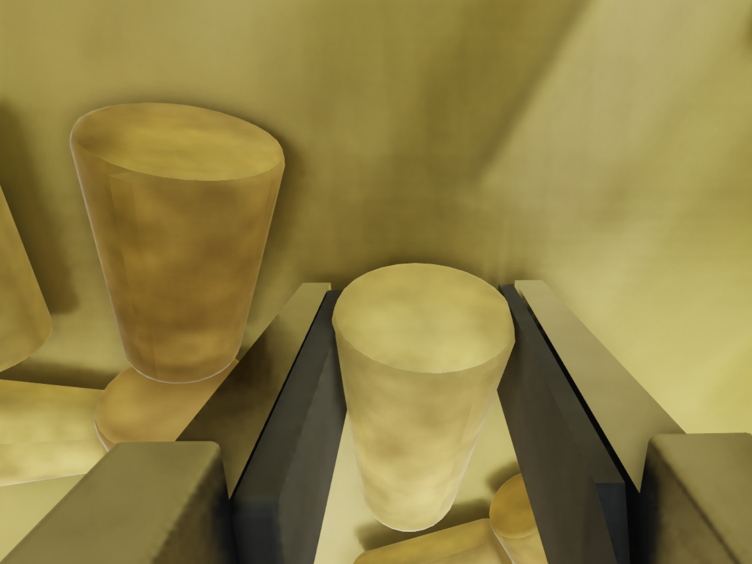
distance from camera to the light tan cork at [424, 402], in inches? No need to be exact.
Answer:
2 inches.
